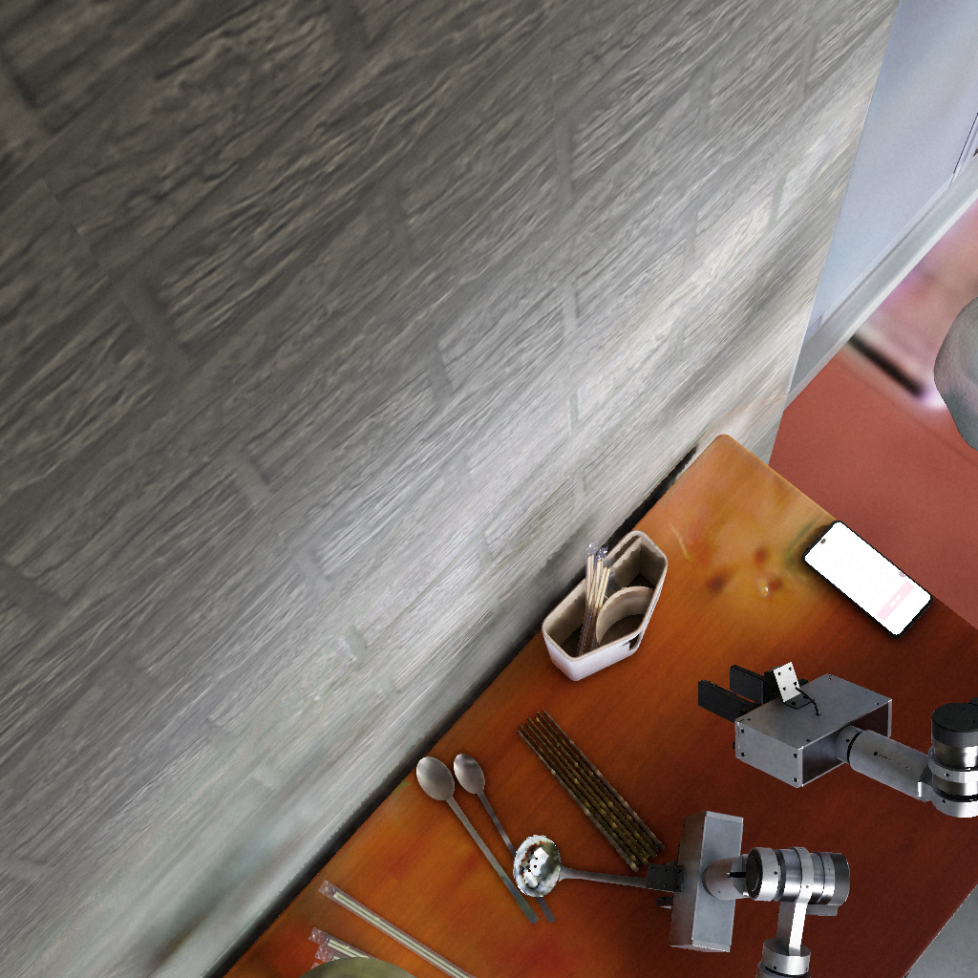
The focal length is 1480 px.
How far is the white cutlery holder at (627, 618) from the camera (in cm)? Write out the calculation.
Real span ~ 19.5 cm
Edges: (557, 667), (666, 555)
Span in pixels = sqrt((666 - 557)**2 + (667 - 555)**2) = 156 px
Distance from the camera = focal length * real span / span in pixels = 1480 * 19.5 / 156 = 185.0 cm
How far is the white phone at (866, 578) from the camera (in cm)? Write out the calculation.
Real span ~ 15.9 cm
Edges: (818, 537), (916, 620)
Span in pixels = sqrt((916 - 818)**2 + (620 - 537)**2) = 128 px
Distance from the camera = focal length * real span / span in pixels = 1480 * 15.9 / 128 = 183.8 cm
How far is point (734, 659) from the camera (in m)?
1.868
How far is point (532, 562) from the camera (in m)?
1.719
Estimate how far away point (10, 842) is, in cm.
107.4
